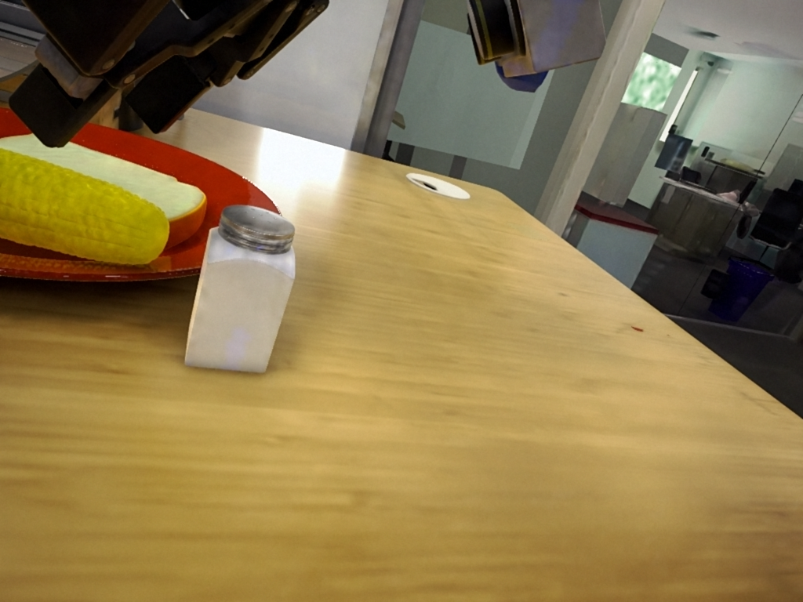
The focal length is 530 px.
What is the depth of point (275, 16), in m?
0.216
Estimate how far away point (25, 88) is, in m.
0.188
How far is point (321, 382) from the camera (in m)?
0.249
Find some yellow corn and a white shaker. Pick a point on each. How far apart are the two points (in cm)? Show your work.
Yellow corn: pixel (34, 212), depth ≈ 23.5 cm
White shaker: pixel (251, 302), depth ≈ 22.1 cm
Offset across the image ≈ 10.7 cm
Depth offset = 23.5 − 22.1 = 1.4 cm
Total distance = √(offset across the image² + depth offset²) = √(10.7² + 1.4²) = 10.8 cm
